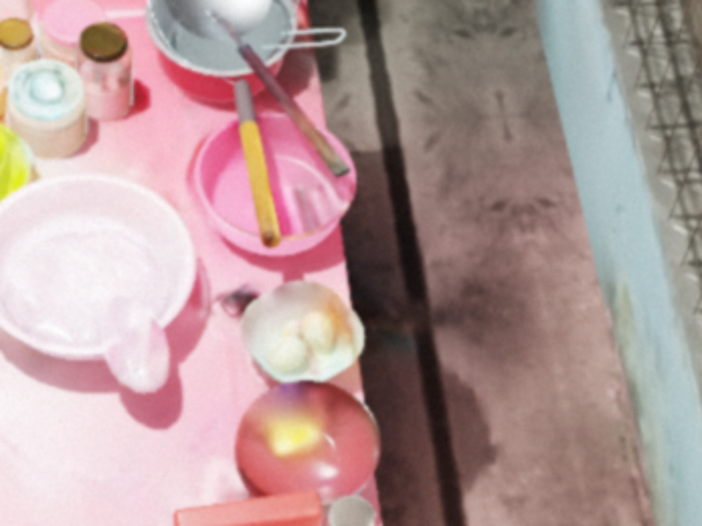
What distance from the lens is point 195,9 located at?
2.608 meters

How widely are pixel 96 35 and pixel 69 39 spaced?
7.6cm

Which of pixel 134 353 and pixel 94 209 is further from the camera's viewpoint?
pixel 94 209

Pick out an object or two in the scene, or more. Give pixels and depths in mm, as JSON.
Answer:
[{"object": "red dish", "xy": [344, 454], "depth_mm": 2286}, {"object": "light pink round basin", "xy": [104, 199], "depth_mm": 2465}]

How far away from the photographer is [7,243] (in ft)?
7.975

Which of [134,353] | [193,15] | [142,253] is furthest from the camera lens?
[193,15]

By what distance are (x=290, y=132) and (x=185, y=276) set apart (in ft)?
0.963

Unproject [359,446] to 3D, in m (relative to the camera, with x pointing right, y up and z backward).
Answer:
(0.010, -0.230, -2.282)

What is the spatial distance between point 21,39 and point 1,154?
0.636ft

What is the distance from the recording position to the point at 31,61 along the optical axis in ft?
8.239

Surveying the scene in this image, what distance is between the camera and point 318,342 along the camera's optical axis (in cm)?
238.6

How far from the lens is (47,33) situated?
257.2cm

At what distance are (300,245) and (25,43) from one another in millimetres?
480

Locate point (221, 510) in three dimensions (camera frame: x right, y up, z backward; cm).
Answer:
(-14.8, -28.3, -209.1)

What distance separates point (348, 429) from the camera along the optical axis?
7.538 ft

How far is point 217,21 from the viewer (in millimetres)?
2595

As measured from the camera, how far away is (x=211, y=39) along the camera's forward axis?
2.591m

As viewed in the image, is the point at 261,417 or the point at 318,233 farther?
the point at 318,233
